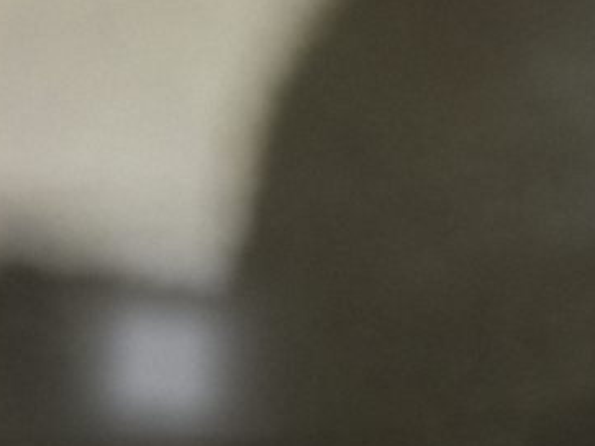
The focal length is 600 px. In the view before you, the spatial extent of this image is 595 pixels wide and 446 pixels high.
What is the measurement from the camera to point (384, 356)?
103mm

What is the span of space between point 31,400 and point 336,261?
0.06 m

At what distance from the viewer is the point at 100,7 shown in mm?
97

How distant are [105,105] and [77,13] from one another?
18 mm

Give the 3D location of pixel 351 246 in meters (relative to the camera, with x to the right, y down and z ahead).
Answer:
(0.009, 0.004, 0.102)

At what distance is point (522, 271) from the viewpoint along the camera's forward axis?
0.10 metres

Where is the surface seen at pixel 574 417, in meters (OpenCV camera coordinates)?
(0.054, 0.038, 0.106)

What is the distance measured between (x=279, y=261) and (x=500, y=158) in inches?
1.69

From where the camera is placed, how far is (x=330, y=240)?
0.10m

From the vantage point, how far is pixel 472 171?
0.334 feet

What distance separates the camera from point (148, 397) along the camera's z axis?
4.01 inches

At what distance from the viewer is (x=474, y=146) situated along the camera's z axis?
10.2 cm

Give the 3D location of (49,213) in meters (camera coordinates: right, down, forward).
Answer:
(-0.043, -0.001, 0.099)

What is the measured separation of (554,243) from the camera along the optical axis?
103 mm

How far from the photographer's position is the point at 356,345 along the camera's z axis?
10.3 cm
